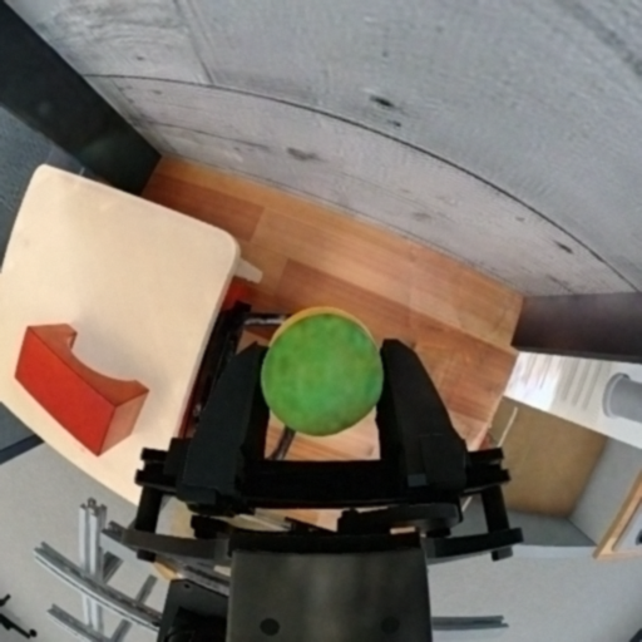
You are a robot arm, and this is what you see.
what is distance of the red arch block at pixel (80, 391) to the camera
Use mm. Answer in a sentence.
The red arch block at pixel (80, 391) lies at roughly 106 millimetres from the camera.
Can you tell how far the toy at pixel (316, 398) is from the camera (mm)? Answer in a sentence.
The toy at pixel (316, 398) appears at a camera distance of 77 millimetres.
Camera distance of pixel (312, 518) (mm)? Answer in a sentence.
The camera sees pixel (312, 518) at a depth of 244 millimetres.
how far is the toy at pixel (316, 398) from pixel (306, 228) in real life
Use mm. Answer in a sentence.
The distance separating pixel (306, 228) and the toy at pixel (316, 398) is roughly 180 millimetres.
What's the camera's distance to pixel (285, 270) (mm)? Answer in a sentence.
The estimated depth of pixel (285, 270) from the camera is 236 millimetres.
